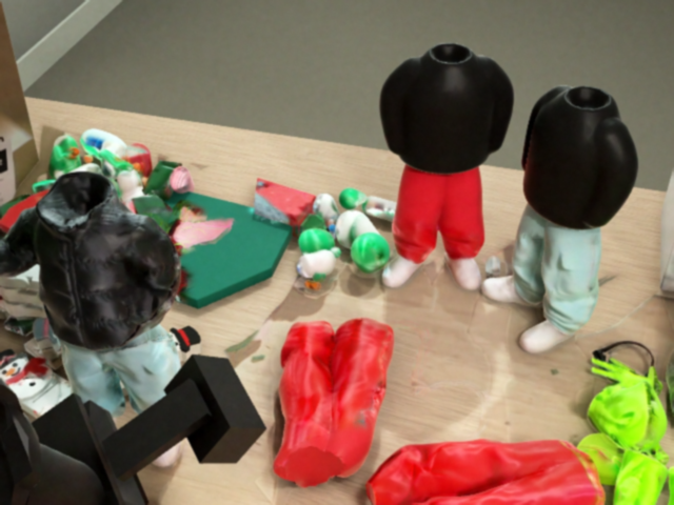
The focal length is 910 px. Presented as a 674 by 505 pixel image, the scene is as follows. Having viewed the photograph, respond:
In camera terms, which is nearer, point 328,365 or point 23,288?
point 328,365

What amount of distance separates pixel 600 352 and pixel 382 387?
6.44 inches

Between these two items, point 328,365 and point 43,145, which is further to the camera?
point 43,145

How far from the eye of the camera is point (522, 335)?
640mm

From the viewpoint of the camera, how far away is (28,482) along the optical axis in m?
0.345

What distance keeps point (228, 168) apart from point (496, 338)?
11.89 inches

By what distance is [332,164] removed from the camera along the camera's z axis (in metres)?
0.817

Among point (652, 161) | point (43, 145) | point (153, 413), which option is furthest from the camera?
point (652, 161)

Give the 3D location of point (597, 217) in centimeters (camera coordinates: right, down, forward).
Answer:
(16.1, -2.2, 56.0)

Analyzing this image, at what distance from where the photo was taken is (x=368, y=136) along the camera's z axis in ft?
7.256

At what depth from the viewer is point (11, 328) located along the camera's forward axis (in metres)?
0.653

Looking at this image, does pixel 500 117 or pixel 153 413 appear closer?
pixel 153 413

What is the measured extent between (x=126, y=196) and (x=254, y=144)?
0.471 ft

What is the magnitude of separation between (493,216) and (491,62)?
187mm

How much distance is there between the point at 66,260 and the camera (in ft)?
1.540

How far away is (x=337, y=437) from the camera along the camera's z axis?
530mm

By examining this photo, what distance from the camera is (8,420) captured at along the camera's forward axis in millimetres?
347

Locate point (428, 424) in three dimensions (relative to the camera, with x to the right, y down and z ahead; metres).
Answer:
(0.059, 0.112, 0.589)

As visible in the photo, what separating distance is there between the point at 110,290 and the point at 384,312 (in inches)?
9.69

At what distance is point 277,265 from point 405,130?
0.160 m

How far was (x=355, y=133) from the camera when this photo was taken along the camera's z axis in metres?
2.223

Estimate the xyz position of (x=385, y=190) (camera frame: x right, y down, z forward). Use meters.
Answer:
(0.042, -0.053, 0.786)

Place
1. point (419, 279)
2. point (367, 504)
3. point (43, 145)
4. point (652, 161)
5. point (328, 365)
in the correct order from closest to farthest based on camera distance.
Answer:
point (367, 504)
point (328, 365)
point (419, 279)
point (43, 145)
point (652, 161)
